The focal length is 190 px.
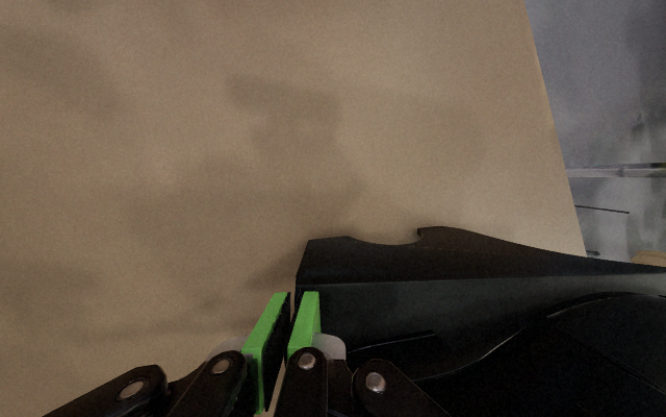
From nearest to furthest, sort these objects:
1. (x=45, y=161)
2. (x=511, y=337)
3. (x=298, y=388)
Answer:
(x=298, y=388)
(x=511, y=337)
(x=45, y=161)

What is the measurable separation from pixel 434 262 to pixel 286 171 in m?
0.127

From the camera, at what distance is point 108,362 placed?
0.149 metres

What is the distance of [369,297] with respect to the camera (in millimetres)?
104

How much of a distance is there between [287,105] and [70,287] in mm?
202

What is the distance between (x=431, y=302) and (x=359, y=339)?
0.147ft

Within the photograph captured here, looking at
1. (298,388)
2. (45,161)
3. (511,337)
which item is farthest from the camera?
(45,161)

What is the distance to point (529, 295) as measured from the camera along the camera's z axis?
110 mm

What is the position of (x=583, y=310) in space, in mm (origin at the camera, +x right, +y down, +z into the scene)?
(123, 50, 95)

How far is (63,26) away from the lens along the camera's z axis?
114 mm

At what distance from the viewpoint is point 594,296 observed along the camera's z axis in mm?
105

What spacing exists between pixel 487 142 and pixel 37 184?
36.6 cm

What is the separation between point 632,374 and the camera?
68 millimetres

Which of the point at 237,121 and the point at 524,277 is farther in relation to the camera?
the point at 237,121

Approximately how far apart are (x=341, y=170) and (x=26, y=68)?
0.662 ft

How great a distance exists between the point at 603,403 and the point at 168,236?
0.751 feet

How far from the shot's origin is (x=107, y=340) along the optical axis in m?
0.147

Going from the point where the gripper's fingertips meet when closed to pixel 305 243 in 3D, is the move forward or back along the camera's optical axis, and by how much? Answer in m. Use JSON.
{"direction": "forward", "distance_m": 0.074}

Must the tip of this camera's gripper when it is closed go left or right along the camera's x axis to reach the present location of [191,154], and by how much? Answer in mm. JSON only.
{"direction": "left", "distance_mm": 84}

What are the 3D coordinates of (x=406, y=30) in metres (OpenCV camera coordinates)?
(0.063, -0.151, 0.164)

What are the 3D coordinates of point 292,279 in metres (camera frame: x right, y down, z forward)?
(-0.037, 0.065, 0.176)

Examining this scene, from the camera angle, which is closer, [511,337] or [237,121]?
[511,337]

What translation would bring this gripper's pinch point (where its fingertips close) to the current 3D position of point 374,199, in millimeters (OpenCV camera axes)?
(58, -61, 84)

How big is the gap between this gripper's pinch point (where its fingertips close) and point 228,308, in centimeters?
10.2

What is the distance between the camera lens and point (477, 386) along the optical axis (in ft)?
0.238

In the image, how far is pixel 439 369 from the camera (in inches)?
3.21
